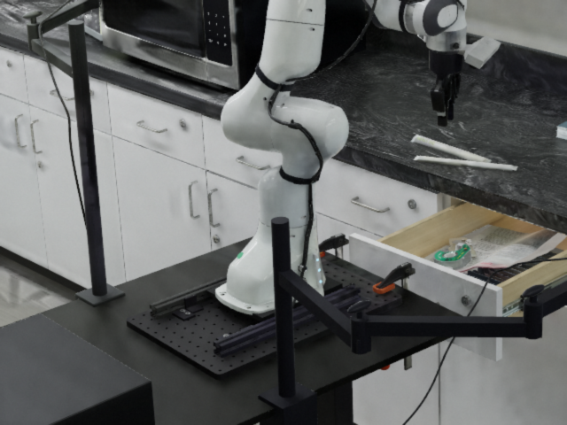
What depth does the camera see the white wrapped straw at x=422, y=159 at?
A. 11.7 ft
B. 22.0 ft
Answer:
A
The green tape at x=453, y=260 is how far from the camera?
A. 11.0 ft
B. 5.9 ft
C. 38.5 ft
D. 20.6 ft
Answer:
A
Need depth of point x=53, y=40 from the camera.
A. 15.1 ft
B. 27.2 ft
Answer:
A
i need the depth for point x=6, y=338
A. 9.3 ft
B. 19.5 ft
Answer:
A
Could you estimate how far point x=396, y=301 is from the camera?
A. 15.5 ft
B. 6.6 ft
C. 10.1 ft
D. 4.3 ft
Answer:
C
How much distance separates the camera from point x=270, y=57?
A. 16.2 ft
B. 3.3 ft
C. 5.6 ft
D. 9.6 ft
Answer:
D
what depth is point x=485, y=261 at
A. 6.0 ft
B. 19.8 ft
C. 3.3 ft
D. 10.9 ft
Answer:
D
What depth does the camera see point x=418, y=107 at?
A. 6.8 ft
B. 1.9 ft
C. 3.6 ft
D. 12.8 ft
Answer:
D
